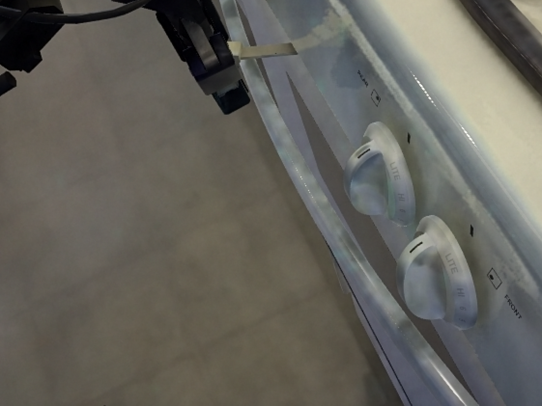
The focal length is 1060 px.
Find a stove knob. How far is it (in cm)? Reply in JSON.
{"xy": [385, 181], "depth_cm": 56.4}
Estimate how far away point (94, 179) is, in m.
1.89
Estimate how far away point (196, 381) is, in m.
1.55
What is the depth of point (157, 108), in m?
1.97
